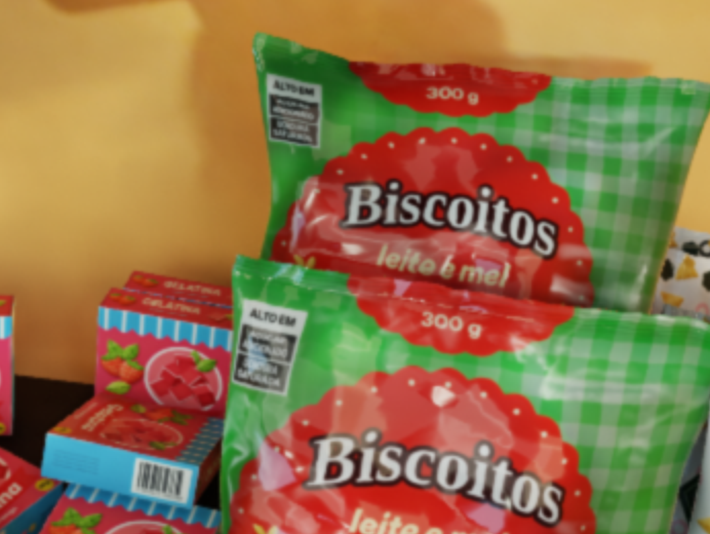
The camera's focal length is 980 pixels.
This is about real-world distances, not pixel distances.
- Calculate the distance from pixel (x=641, y=243) to pixel (x=167, y=479).
- about 28.2 centimetres
- Which is closest to the camera between pixel (x=167, y=479) and pixel (x=417, y=411)?
- pixel (x=417, y=411)
- What's nearer the camera in this picture, pixel (x=604, y=438) or pixel (x=622, y=101)?
- pixel (x=604, y=438)
- Range to pixel (x=224, y=456)?
- about 44.8 centimetres
- Pixel (x=641, y=243) is how far from the camera?
- about 48.1 centimetres
- How long would a straight line from pixel (x=312, y=153) to pixel (x=417, y=411) be?
- about 13.9 centimetres
- How far into the scene is pixel (x=312, y=153), counting from the camera?
- about 48.6 centimetres
- Give an estimate of the distance between pixel (x=224, y=456) and pixel (x=604, y=438).
- about 17.0 centimetres
